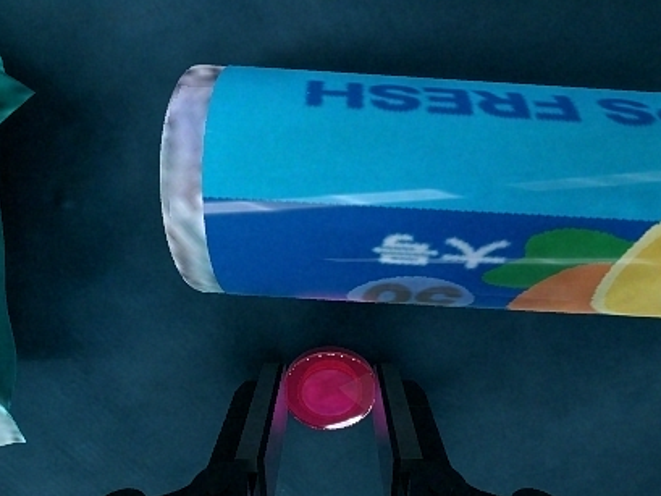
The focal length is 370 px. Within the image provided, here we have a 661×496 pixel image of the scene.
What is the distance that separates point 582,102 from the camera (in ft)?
0.20

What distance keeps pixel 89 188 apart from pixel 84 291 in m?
0.03

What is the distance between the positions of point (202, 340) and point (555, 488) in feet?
0.47

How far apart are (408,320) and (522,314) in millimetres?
36

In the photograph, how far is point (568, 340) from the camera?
11.7cm

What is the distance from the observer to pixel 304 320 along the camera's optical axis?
0.12 metres

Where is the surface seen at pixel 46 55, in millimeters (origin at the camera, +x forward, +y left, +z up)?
(91, 70, 47)

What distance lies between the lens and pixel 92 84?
0.09m

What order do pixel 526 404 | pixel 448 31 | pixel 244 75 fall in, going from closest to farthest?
pixel 244 75 < pixel 448 31 < pixel 526 404

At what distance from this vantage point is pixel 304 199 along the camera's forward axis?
5.6cm

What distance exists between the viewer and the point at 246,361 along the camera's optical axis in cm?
12.0

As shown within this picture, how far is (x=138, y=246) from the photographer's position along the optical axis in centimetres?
10.7

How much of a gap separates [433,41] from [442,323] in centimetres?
7.9

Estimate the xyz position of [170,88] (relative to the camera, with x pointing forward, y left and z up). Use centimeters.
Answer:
(9.3, 4.0, 4.0)

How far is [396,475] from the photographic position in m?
0.08

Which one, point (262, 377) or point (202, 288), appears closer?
point (202, 288)

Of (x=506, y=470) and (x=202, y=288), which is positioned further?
(x=506, y=470)

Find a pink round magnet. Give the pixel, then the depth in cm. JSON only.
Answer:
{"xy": [315, 399], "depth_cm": 11.6}
